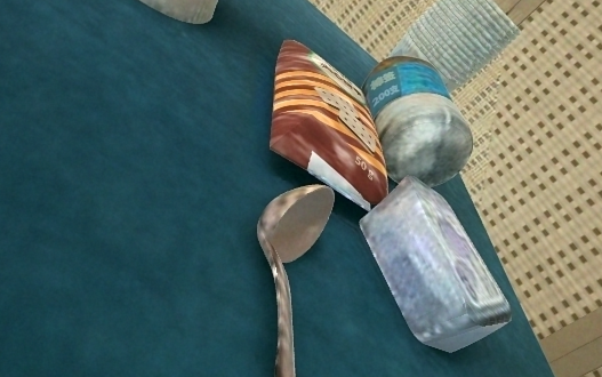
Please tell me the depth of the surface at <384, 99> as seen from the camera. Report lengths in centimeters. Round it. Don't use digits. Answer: Forty centimetres.
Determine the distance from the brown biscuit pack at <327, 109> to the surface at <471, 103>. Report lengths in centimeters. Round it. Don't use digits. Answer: Sixty-nine centimetres.
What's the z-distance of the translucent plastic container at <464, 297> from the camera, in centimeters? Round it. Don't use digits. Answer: Twenty-five centimetres.
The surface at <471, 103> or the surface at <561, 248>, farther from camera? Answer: The surface at <471, 103>.
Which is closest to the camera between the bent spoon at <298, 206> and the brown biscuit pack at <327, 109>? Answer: The bent spoon.
